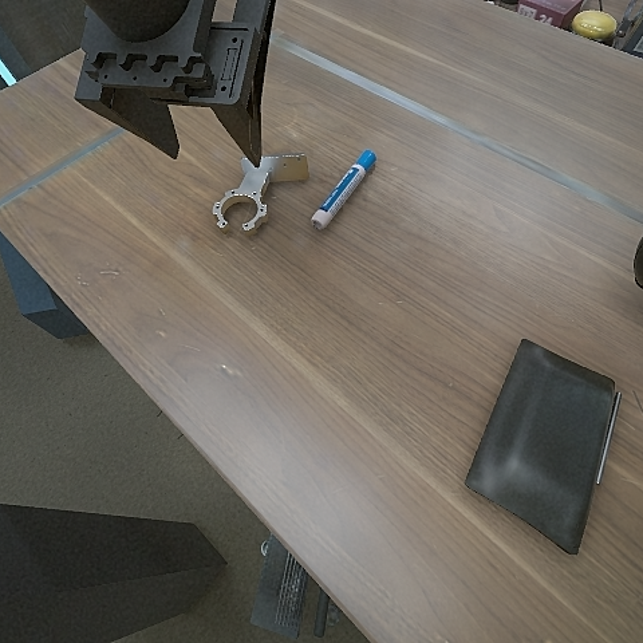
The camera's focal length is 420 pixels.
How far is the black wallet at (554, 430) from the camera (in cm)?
34.4
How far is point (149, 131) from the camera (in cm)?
30.9
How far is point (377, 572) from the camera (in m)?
0.306
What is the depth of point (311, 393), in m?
0.372
